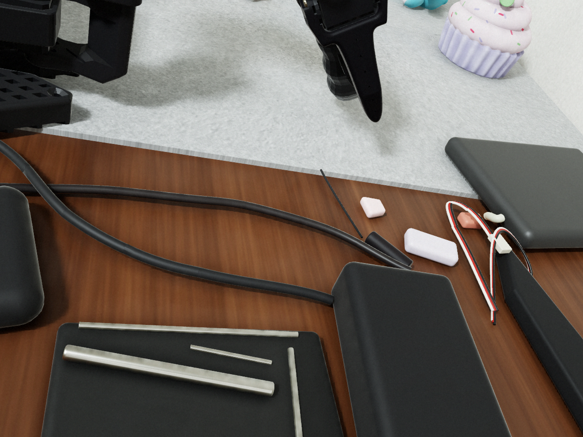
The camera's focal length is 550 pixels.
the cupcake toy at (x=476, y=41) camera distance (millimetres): 575
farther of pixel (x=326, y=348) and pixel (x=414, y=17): pixel (x=414, y=17)
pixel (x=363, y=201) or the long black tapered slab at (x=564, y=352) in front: long black tapered slab at (x=564, y=352)
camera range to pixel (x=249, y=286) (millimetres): 271
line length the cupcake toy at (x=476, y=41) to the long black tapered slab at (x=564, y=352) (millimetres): 383
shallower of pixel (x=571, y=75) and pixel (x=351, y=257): pixel (x=351, y=257)
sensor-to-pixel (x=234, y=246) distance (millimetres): 298
